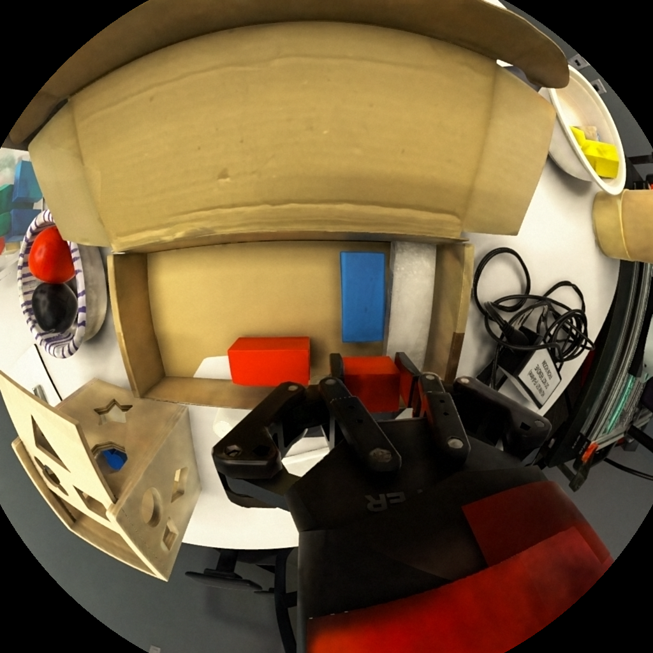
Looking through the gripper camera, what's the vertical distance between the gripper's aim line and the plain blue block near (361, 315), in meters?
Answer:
up by 0.033
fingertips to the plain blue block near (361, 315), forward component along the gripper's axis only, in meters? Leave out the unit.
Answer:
0.007
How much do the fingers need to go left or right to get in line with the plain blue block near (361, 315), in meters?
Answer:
left by 0.004
